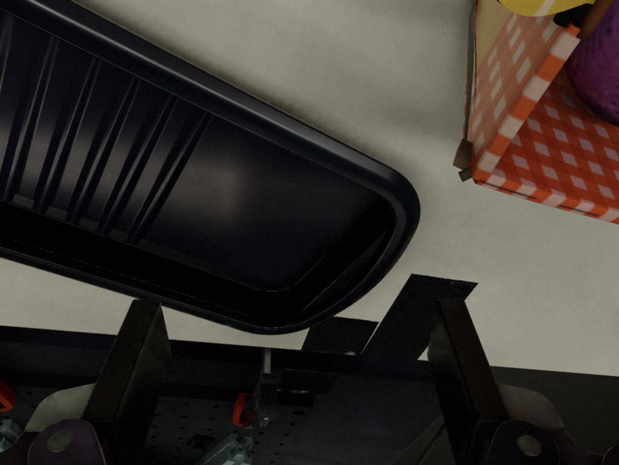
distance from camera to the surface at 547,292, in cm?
approx. 35.3 cm
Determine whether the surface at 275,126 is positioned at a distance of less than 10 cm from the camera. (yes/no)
no
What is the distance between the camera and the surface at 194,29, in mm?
approx. 207 mm
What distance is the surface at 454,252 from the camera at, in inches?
approx. 12.5 in
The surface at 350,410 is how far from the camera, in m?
approx. 0.486 m
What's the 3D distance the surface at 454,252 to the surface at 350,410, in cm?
approx. 23.9 cm
